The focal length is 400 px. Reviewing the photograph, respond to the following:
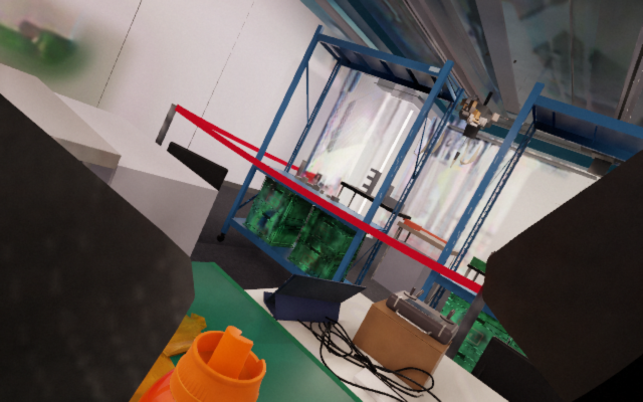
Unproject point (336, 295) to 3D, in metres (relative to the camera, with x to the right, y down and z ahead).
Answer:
(0.039, 0.252, 1.052)

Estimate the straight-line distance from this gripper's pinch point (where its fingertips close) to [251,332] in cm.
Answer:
78.7

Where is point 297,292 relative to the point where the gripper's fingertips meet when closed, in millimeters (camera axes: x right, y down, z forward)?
(-63, 209, 880)

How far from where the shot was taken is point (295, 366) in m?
0.788

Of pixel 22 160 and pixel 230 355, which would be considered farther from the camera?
pixel 230 355

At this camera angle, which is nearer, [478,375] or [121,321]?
[121,321]

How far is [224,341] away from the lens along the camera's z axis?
0.243 meters

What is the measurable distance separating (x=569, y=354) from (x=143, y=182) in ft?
5.776

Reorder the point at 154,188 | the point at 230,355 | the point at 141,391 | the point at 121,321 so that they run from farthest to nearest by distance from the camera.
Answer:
the point at 154,188, the point at 141,391, the point at 230,355, the point at 121,321

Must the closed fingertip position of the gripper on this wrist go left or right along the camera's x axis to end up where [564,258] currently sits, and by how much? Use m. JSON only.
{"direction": "right", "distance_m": 0.038}

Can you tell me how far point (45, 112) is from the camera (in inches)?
60.60

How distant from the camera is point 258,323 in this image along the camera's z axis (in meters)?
0.881

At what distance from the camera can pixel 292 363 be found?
0.793 metres

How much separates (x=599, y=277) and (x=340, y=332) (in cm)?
105.9

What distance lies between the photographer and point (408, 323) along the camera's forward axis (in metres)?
1.029

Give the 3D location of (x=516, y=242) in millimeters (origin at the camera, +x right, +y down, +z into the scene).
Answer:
(42, 9, 84)

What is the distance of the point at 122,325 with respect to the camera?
0.067 metres

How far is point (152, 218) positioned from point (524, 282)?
184.3cm

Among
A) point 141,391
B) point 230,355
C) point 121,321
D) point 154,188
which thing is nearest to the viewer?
point 121,321

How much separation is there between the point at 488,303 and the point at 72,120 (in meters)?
1.897

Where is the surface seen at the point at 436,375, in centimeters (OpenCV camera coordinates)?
(32.3, 49.0, 111.3)

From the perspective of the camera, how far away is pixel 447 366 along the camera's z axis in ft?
3.997

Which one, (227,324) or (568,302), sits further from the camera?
(227,324)

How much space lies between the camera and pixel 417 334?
3.219ft

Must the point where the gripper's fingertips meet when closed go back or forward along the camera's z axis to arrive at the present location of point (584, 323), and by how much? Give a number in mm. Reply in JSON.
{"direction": "back", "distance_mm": 37}
